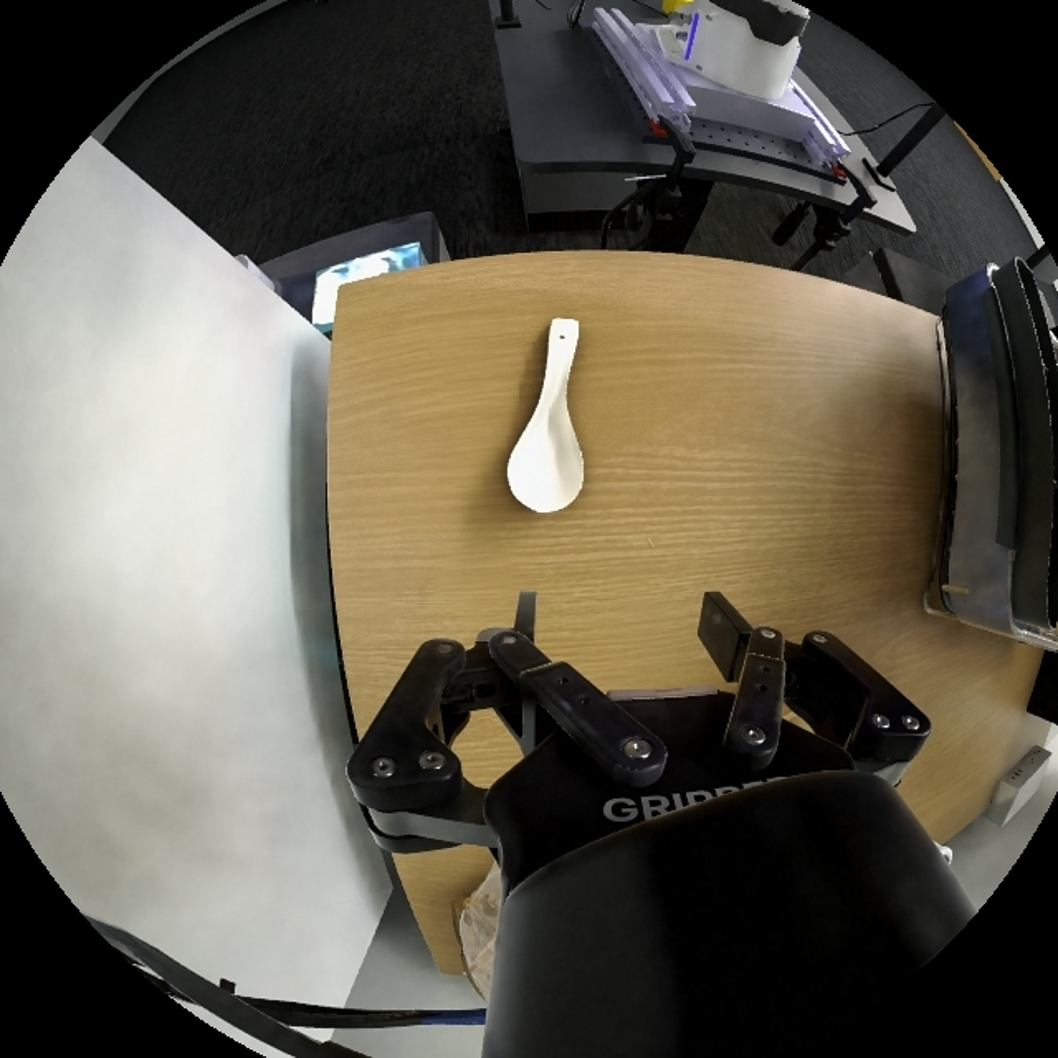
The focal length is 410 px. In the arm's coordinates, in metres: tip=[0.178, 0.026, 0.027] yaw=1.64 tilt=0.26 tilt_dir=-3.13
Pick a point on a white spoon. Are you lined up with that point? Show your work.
White spoon: at (552, 485)
Where the gripper would land: (594, 579)
Offset right in the image ≈ -0.027 m
Offset up in the image ≈ 0.059 m
Image right, in the arm's axes = (cos(yaw), sin(yaw)) = (cos(1.64), sin(1.64)) = (-0.069, 0.998)
Image up, in the arm's axes = (-sin(yaw), cos(yaw)) = (-0.998, -0.069)
Move = offset right · image right + offset up · image up = -0.027 · (-0.069, 0.998) + 0.059 · (-0.998, -0.069) = (-0.057, -0.031) m
Goal = tip + move = (0.178, 0.026) + (-0.057, -0.031) = (0.121, -0.005) m
Distance to move = √((-0.057)² + (-0.031)²) = 0.065 m
Lined up (within 0.02 m)? 0.065 ≥ 0.02, so no
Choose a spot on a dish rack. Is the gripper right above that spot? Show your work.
Dish rack: at (969, 544)
Where the gripper would land: (594, 579)
Offset right in the image ≈ 0.279 m
Offset up in the image ≈ 0.026 m
Image right, in the arm's axes = (cos(yaw), sin(yaw)) = (cos(1.64), sin(1.64)) = (-0.069, 0.998)
Image up, in the arm's axes = (-sin(yaw), cos(yaw)) = (-0.998, -0.069)
Move = offset right · image right + offset up · image up = 0.279 · (-0.069, 0.998) + 0.026 · (-0.998, -0.069) = (-0.045, 0.277) m
Goal = tip + move = (0.178, 0.026) + (-0.045, 0.277) = (0.133, 0.303) m
Distance to move = √((-0.045)² + 0.277²) = 0.281 m
Lined up (within 0.02 m)? 0.281 ≥ 0.02, so no
